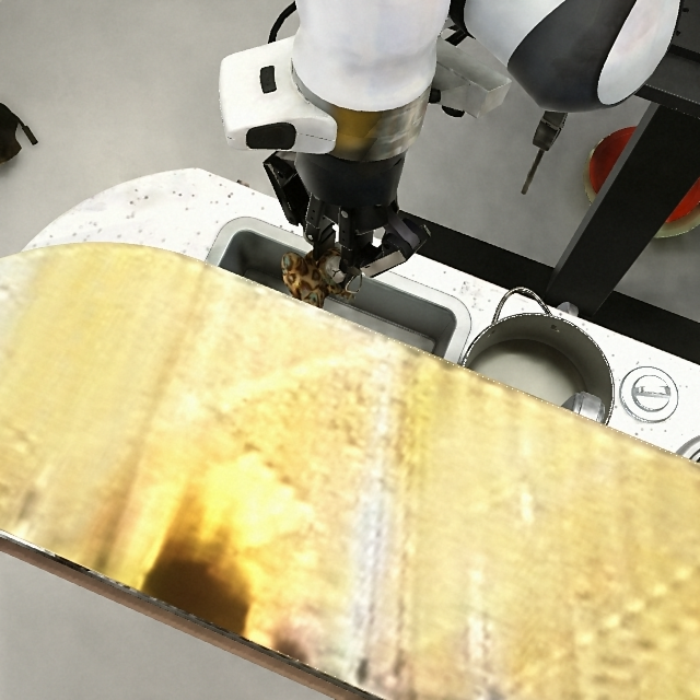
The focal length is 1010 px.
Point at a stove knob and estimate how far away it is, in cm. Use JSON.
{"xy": [651, 394], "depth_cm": 89.8}
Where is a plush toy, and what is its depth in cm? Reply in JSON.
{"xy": [314, 284], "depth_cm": 77.7}
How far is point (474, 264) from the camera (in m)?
1.526
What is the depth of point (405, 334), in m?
0.997
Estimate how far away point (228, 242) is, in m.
0.947
